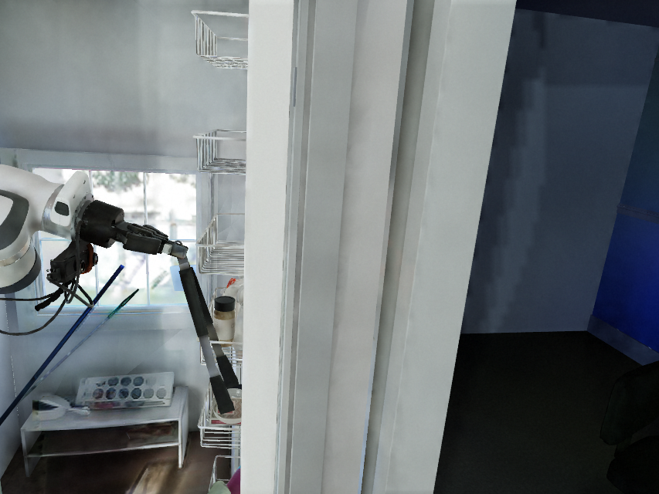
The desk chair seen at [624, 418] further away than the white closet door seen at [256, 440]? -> Yes
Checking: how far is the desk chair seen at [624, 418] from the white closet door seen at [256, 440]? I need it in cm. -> 195 cm
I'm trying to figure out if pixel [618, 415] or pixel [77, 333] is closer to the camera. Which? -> Pixel [618, 415]
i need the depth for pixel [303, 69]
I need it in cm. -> 112 cm
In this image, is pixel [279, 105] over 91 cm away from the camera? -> No
